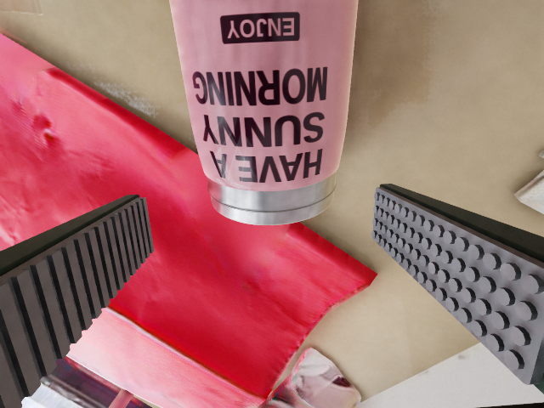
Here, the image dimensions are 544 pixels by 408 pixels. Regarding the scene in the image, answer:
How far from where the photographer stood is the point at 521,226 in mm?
182

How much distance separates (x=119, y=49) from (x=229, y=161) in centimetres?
15.4

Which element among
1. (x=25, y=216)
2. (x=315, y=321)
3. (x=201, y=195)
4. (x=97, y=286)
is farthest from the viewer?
(x=25, y=216)

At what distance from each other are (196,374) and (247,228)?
0.203m

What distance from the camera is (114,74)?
21.4cm

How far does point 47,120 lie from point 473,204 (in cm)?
33.7

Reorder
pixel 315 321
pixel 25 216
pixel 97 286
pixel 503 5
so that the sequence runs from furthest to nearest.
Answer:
pixel 25 216 > pixel 315 321 > pixel 503 5 > pixel 97 286

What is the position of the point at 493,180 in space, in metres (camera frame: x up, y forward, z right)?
(0.015, 0.174, 0.140)

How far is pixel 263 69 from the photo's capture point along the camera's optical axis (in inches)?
4.06

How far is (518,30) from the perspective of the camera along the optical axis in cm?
13.8

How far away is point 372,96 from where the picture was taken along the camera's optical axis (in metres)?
0.171

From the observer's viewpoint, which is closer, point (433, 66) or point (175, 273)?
point (433, 66)

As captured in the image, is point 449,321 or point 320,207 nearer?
point 320,207

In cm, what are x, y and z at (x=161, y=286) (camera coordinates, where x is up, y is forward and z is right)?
(-8.1, 26.8, -10.7)

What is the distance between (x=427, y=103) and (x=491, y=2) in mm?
51

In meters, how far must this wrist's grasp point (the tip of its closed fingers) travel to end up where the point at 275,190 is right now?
0.014

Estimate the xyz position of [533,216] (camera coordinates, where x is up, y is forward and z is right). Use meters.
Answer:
(-0.008, 0.177, 0.168)

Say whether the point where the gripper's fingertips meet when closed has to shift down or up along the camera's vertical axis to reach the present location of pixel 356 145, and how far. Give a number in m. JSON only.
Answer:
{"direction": "up", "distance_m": 0.042}

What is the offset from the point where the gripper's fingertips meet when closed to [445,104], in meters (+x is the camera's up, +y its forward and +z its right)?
(0.060, 0.040, 0.107)

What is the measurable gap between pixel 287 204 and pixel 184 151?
0.125 m

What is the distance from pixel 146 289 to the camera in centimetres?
27.4

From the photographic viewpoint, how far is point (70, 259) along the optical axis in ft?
0.199

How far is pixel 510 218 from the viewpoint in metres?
0.182

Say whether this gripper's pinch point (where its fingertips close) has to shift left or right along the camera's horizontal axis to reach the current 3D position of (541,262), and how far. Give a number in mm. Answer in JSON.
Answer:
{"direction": "right", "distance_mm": 50}

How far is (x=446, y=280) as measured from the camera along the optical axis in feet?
0.219

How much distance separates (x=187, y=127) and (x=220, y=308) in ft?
0.547

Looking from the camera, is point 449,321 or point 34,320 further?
point 449,321
